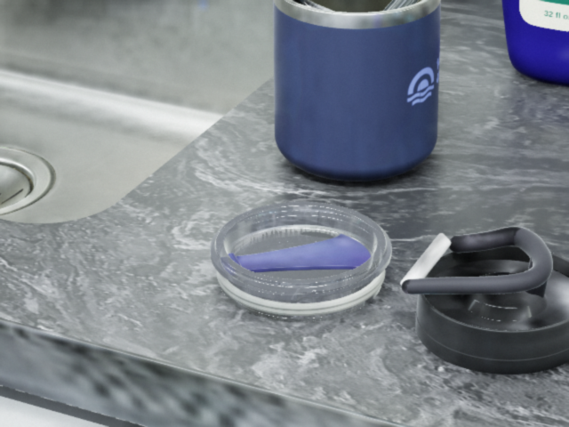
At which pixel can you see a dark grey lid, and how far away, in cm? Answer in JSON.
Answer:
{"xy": [508, 281], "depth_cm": 86.1}

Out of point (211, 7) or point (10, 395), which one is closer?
point (10, 395)

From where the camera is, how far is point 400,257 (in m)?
0.97

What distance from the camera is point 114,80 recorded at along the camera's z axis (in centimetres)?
144.4

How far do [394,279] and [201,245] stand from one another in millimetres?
103

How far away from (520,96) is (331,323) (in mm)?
283

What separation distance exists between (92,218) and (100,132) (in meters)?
0.43

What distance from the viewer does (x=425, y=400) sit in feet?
2.79

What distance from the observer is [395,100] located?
39.79 inches

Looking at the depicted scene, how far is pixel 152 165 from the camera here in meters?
1.39

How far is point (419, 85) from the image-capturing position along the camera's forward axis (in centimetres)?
101.7

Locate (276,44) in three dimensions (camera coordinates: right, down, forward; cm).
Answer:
(-0.4, -9.0, 102.7)

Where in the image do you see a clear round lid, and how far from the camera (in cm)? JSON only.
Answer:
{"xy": [302, 239], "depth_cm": 96.3}

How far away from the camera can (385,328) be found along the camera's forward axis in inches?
35.68

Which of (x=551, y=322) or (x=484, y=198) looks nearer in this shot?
(x=551, y=322)

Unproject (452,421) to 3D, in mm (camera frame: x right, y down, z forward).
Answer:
(73, 90, 837)

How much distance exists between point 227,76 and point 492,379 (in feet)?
1.88

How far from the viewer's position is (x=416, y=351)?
888mm
